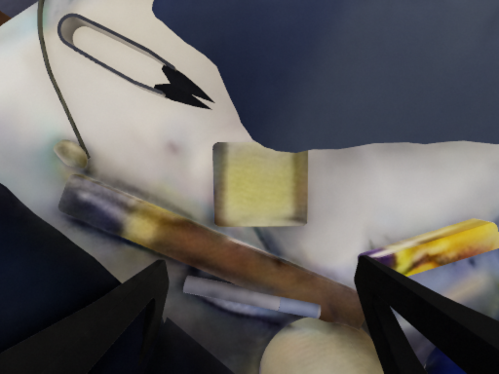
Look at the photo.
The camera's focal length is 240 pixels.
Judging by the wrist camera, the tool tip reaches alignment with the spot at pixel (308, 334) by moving down.
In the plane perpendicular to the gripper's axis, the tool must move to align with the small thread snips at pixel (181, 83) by 5 centimeters left and 7 centimeters up.
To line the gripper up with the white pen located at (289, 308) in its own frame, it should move 2 centimeters right and 7 centimeters down.
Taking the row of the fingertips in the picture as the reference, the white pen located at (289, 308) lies below it.
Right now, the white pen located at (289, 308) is 8 centimeters from the gripper tips.
